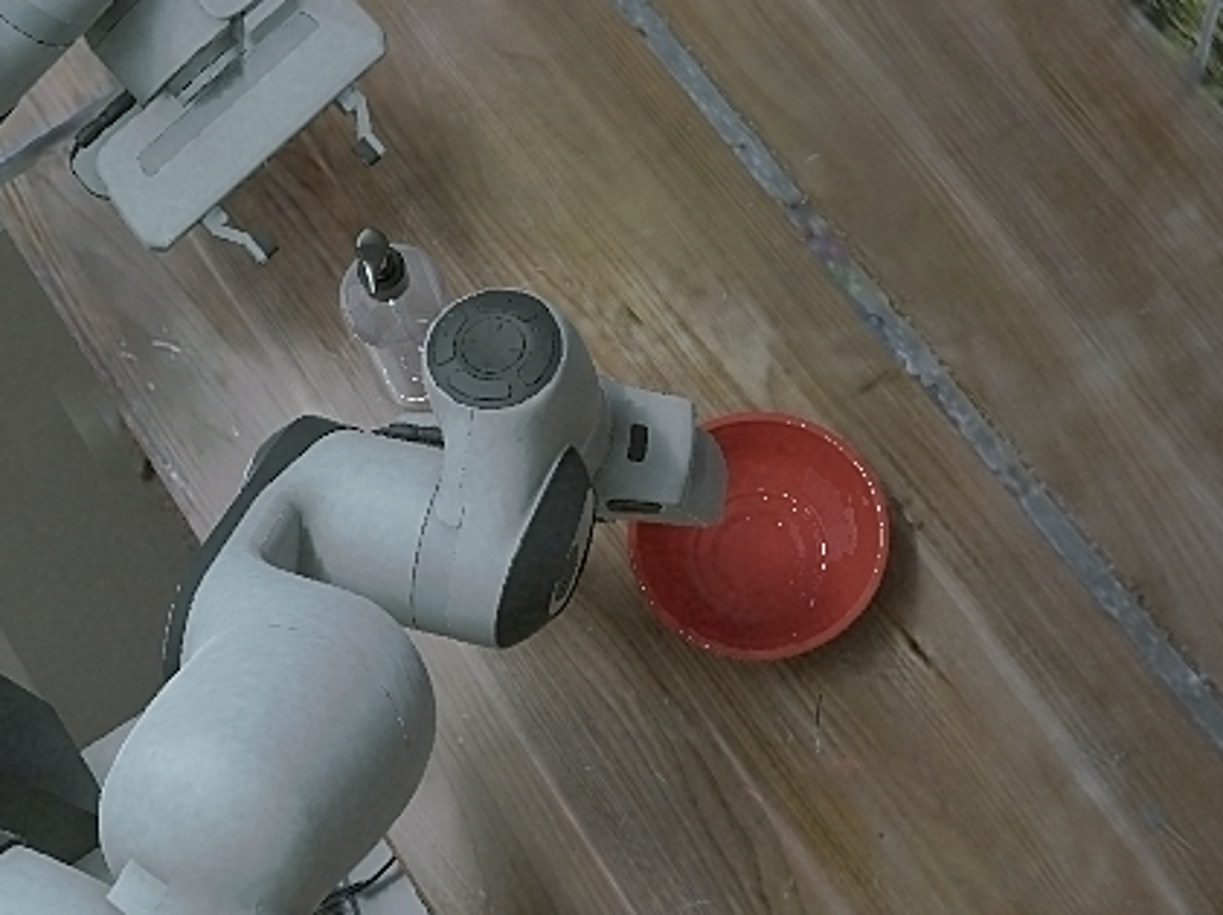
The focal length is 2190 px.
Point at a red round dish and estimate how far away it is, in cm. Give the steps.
Position in the image: (788, 553)
Endpoints: (690, 641), (839, 437)
Apparent span = √((839 - 690)² + (641 - 437)²) = 253 px
Physical span ≈ 16.3 cm
Distance = focal length · physical span / apparent span = 2190 · 16.3 / 253 = 141.1 cm
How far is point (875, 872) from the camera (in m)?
1.379
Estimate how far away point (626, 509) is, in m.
1.233
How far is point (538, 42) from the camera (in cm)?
157.3
